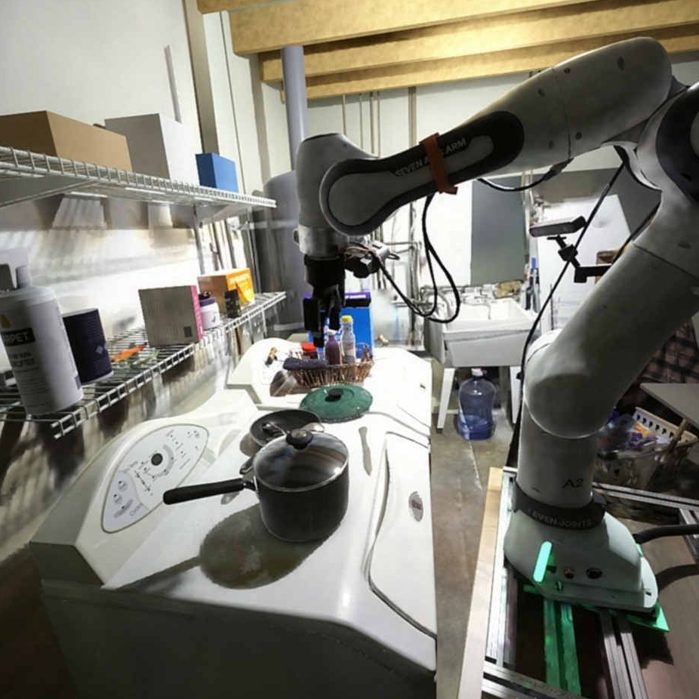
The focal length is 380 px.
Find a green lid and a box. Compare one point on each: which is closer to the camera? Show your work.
Green lid: pixel (322, 401), depth ≈ 126.0 cm
Box: pixel (160, 312), depth ≈ 94.4 cm
Compare the depths: 94.4 < 126.0
Closer to the camera: box
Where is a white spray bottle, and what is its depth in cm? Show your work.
Position in the image: (26, 328)
Edge pixels: (8, 249), (54, 411)
Size in pixels = √((54 − 8)² + (411 − 249)²) = 168 px
Actual size ≈ 25.3 cm
Distance from the camera = focal length × actual size / size in pixels = 380 × 25.3 / 168 = 57.2 cm
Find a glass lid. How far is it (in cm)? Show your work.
Position in the image: (298, 463)
Edge pixels: (257, 479), (343, 442)
Size in pixels = √((343 − 257)² + (479 − 442)²) = 94 px
Actual size ≈ 18.9 cm
Distance from the camera = focal length × actual size / size in pixels = 380 × 18.9 / 94 = 76.4 cm
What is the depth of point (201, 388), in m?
1.640
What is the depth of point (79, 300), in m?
1.023
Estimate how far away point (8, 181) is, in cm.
73.3
